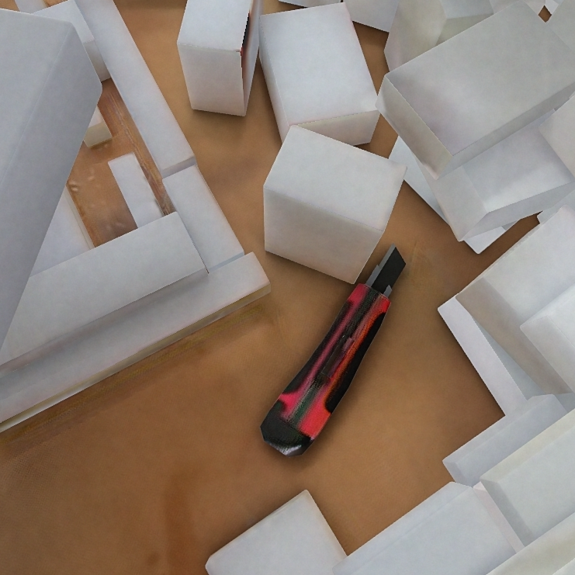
Q: Are the camera and the spot at column 106, row 427 separated by more than 0.6 metres?
A: no
Q: Give the 3D distance separating the spot at column 231, row 178 and the loose foam block near column 506, row 63. Give it in metres.
A: roughly 0.229 metres
Q: The white foam block near column 323, row 233 — depth in metres?
A: roughly 0.332 metres
Q: Would the spot at column 351, row 303 be farther from the viewpoint than the loose foam block near column 506, row 63?
A: yes
Q: Could you estimate how far the spot at column 349, row 192 is from the camera in metres?
A: roughly 0.303 metres
Q: Work out how far the spot at column 106, row 427 is from the white foam block near column 323, row 233. Give it in metres.
A: roughly 0.218 metres
Q: Which of the spot at column 497, row 538 and the spot at column 231, row 178 is the camera farther from?
A: the spot at column 231, row 178
Q: The spot at column 500, row 113 vs the spot at column 165, row 12: is the first one farther from the camera?
A: no
